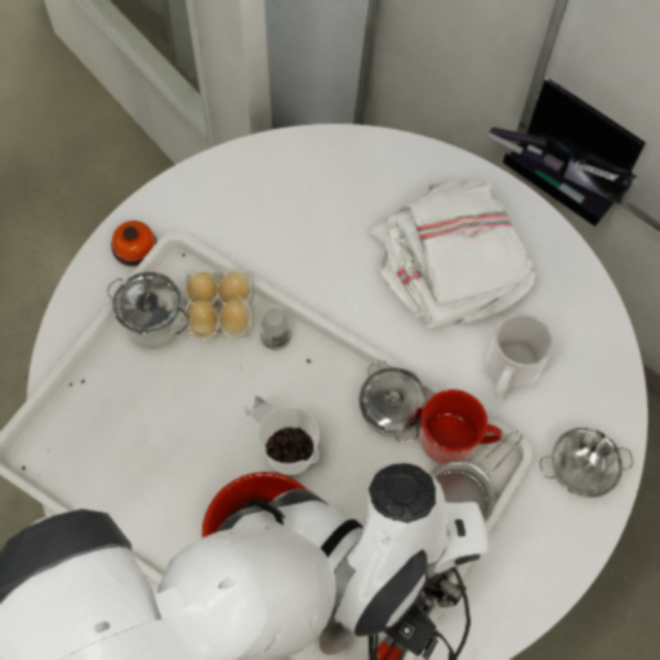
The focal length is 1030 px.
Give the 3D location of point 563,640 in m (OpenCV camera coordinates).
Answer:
(0.470, 0.623, 2.075)

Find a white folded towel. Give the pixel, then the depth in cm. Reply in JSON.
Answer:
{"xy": [417, 289], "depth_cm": 153.0}

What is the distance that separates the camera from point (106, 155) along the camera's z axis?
2539 mm

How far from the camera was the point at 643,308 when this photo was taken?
207.5cm

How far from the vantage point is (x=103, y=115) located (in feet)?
8.493

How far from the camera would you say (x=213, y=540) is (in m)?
0.784

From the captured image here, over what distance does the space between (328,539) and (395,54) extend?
4.034ft

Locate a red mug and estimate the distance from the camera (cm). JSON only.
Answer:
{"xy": [463, 424], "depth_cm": 149.0}

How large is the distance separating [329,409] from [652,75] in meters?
0.714

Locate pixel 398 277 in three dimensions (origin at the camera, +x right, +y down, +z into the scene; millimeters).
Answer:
(104, -78, 1553)

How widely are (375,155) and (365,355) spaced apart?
363mm

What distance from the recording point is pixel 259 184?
5.452ft

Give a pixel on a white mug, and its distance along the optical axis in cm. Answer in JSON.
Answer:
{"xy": [517, 335], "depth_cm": 152.6}

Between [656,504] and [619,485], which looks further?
[656,504]

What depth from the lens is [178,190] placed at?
65.21 inches

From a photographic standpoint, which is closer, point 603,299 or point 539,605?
point 539,605

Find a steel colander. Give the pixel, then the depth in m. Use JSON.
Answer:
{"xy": [589, 440], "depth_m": 1.465}

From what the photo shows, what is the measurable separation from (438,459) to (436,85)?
2.841ft

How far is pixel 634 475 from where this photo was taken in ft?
4.821

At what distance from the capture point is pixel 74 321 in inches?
61.38

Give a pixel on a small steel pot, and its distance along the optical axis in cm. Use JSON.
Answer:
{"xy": [395, 433], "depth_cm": 145.2}

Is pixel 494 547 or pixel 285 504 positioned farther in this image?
pixel 494 547
